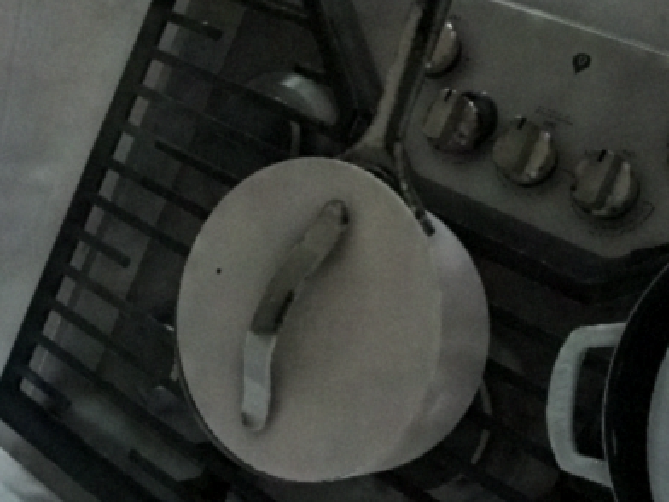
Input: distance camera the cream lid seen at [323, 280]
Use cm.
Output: 58.6 centimetres
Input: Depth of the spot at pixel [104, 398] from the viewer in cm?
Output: 91.3 centimetres
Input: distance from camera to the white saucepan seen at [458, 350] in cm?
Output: 58.3 centimetres
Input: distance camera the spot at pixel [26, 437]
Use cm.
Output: 87.0 centimetres
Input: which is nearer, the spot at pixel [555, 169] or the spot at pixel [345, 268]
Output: the spot at pixel [345, 268]
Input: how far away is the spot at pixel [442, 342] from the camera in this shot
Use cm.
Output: 56.1 centimetres
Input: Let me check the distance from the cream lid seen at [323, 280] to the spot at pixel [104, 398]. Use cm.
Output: 40.9 centimetres
